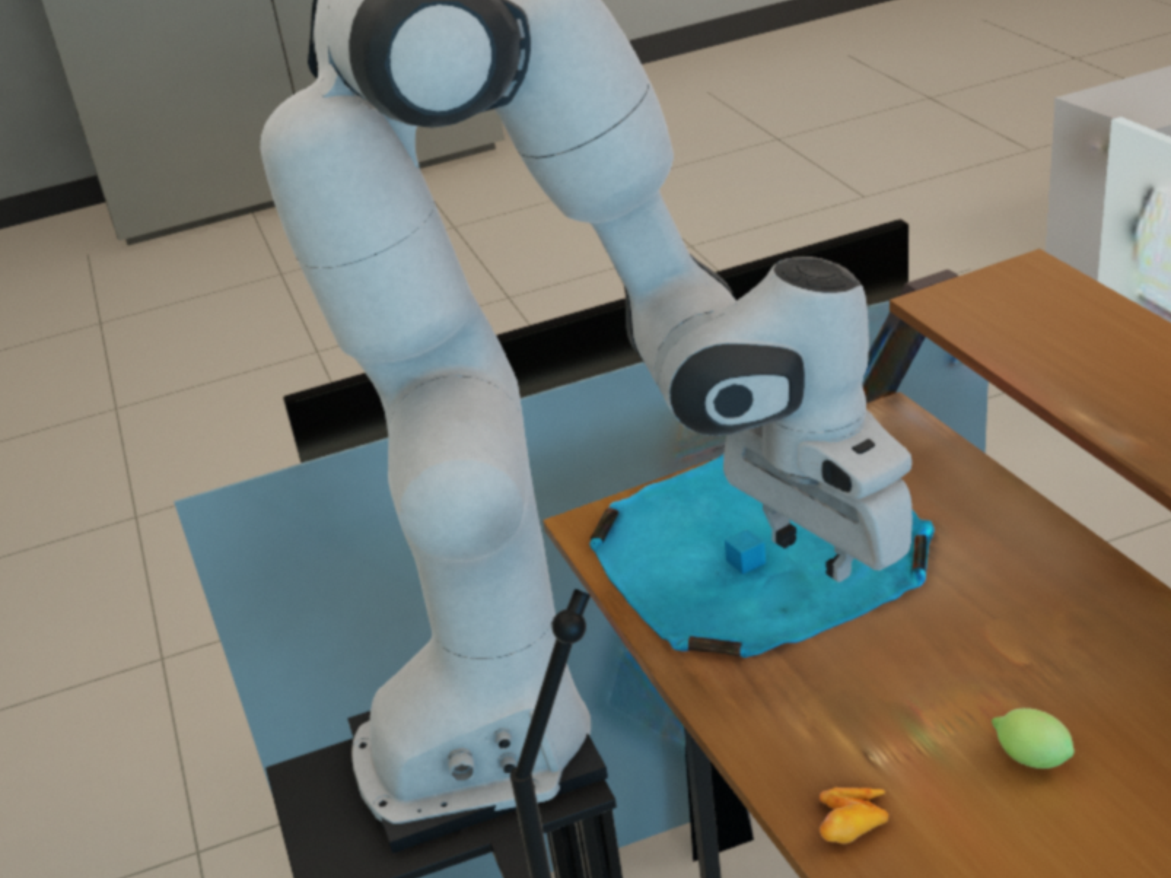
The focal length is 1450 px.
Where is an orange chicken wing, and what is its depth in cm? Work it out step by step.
Location: (843, 799)
Edges: (827, 815), (888, 815)
Size in pixels = 888 - 827 = 61 px
True size ~ 5.0 cm
Distance from the camera = focal length * true size / size in pixels = 1450 * 5.0 / 61 = 118.9 cm
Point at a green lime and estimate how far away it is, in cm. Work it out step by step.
Location: (1027, 744)
Edges: (1023, 708), (1046, 768)
Size in pixels = sqrt((1046 - 1023)**2 + (768 - 708)**2) = 64 px
True size ~ 4.9 cm
Distance from the camera = focal length * true size / size in pixels = 1450 * 4.9 / 64 = 111.0 cm
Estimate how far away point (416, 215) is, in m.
1.03
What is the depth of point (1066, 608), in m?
1.33
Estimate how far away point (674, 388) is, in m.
1.18
